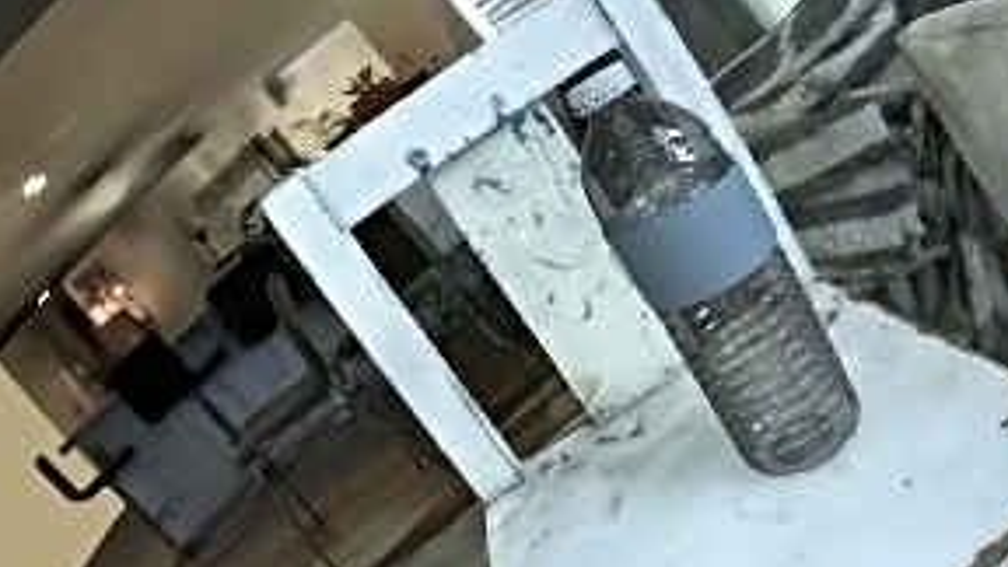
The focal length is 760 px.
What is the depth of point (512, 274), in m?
0.46
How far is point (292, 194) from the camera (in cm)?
42.6
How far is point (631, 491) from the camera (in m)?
0.41
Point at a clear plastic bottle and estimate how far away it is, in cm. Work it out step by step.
Pixel: (778, 386)
Edge pixels: (658, 317), (779, 244)
Span in pixels = √((779 - 658)² + (317 - 244)²) = 141 px
Actual span ≈ 6.0 cm
Distance = focal length × actual span / span in pixels = 760 × 6.0 / 141 = 32.3 cm
